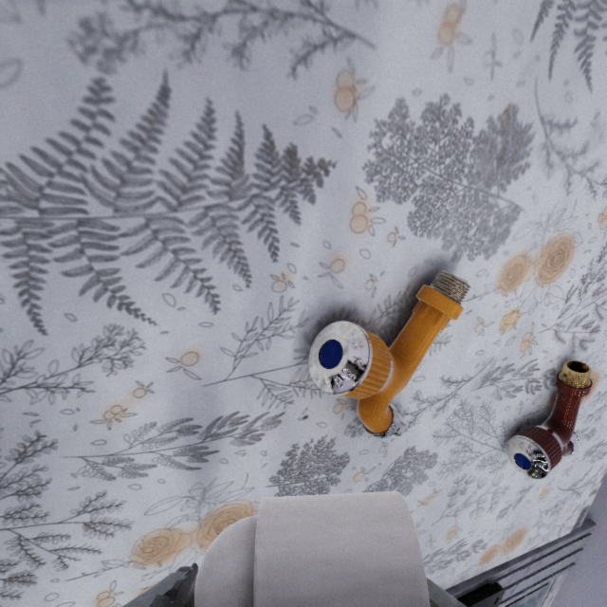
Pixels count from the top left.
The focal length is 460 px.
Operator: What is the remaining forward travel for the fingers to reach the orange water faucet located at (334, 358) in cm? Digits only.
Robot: 12.1
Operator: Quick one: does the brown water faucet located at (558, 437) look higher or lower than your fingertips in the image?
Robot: higher
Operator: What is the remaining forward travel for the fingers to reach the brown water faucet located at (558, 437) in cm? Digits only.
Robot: 23.5
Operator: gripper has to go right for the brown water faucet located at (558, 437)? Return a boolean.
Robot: true
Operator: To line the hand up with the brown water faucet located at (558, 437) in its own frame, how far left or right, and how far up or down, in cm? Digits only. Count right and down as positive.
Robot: (22.3, 16.1)
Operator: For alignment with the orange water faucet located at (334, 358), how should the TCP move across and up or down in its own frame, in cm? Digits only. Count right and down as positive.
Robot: (1.8, 1.3)
